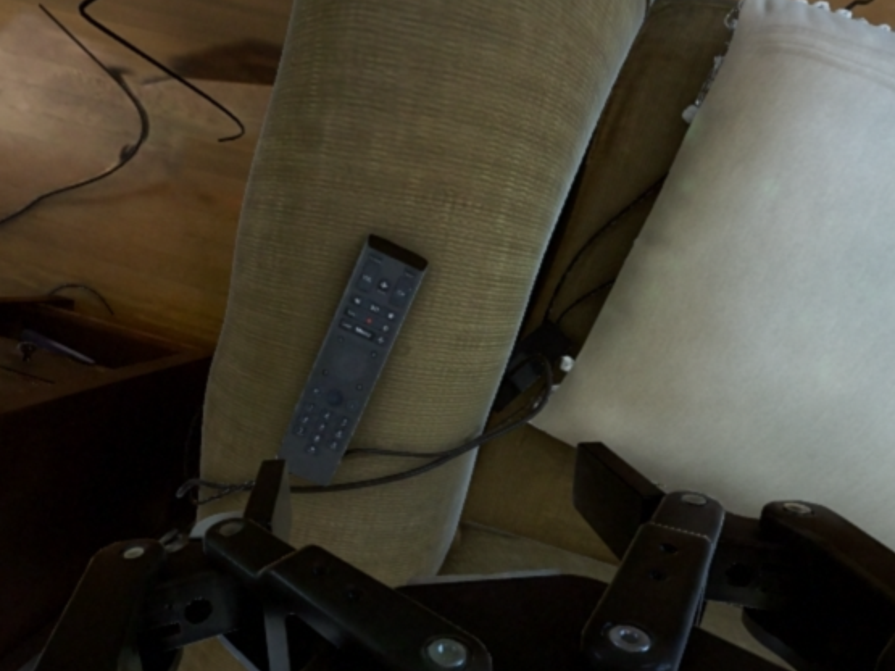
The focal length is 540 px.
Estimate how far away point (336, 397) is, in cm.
38.2
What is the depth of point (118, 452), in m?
0.817
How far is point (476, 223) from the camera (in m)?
0.383
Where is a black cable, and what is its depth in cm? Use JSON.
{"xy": [328, 487], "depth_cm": 42.6}
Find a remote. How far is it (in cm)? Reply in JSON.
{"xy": [394, 266], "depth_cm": 36.4}
